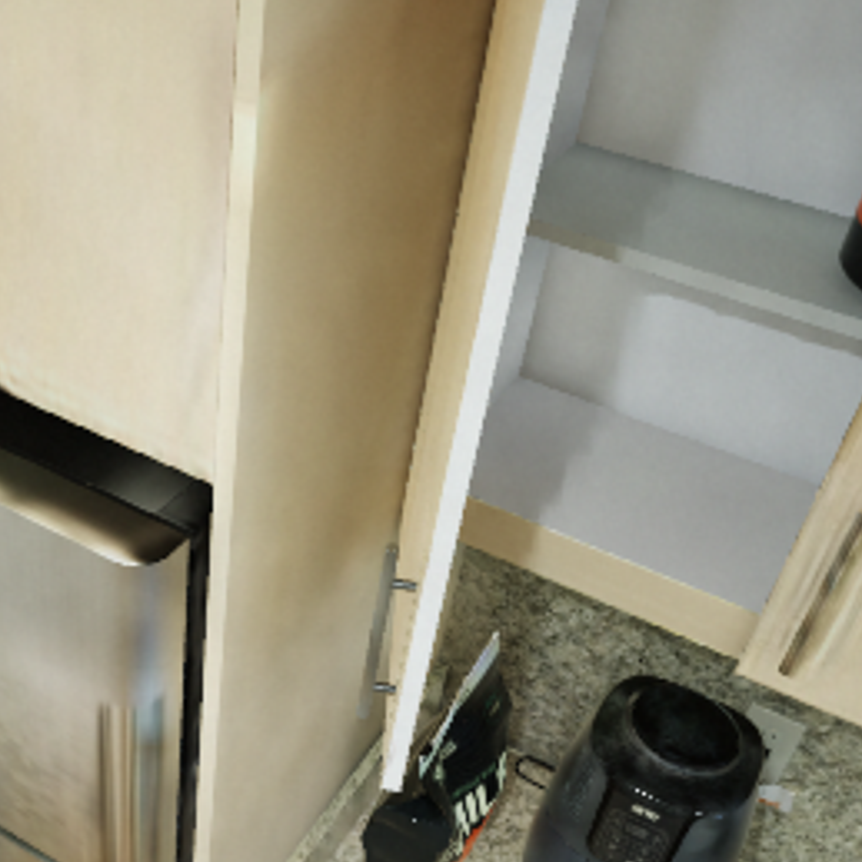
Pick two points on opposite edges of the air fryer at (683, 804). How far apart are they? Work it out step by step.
Real span ≈ 24.8 cm
Endpoints: (569, 747), (748, 836)
Span in pixels = √((748 − 569)² + (836 − 747)²) = 200 px
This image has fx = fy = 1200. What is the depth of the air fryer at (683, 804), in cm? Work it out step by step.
Depth = focal length × real span / span in pixels = 1200 × 24.8 / 200 = 148.8 cm
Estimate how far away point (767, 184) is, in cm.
127.9
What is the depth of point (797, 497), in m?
1.407
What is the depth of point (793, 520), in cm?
137.2
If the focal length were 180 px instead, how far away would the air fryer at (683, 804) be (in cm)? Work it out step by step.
Depth = focal length × real span / span in pixels = 180 × 24.8 / 200 = 22.3 cm
